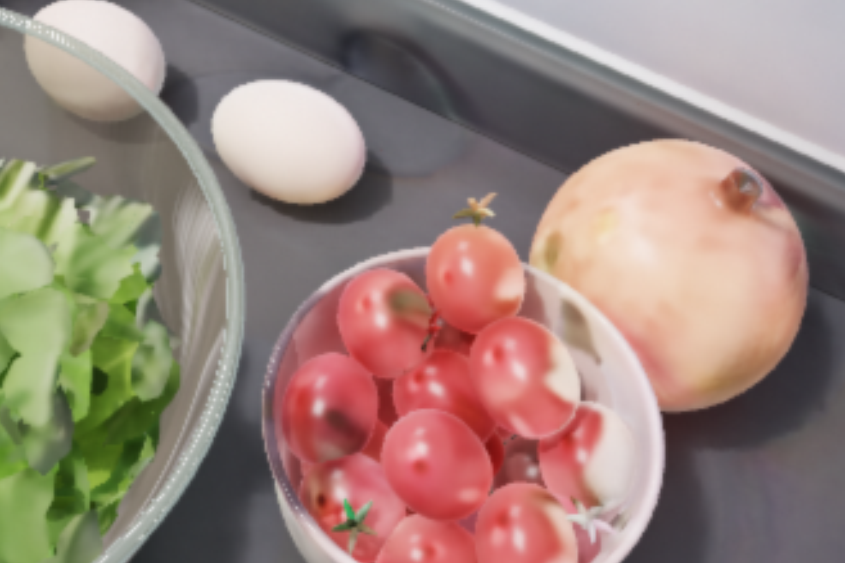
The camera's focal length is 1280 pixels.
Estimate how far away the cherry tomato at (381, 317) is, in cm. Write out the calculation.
True size ≈ 3.2 cm
Opposite edges: (347, 283), (423, 359)
Apparent size = √((423 - 347)² + (359 - 283)²) = 107 px
Distance = focal length · true size / apparent size = 1280 · 3.2 / 107 = 38.3 cm
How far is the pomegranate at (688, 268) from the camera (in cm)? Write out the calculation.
True size ≈ 8.4 cm
Opposite edges: (593, 161), (775, 365)
Apparent size = √((775 - 593)² + (365 - 161)²) = 273 px
Distance = focal length · true size / apparent size = 1280 · 8.4 / 273 = 39.4 cm
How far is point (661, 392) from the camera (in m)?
0.395
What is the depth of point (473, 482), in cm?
34.7
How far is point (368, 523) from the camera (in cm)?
35.0
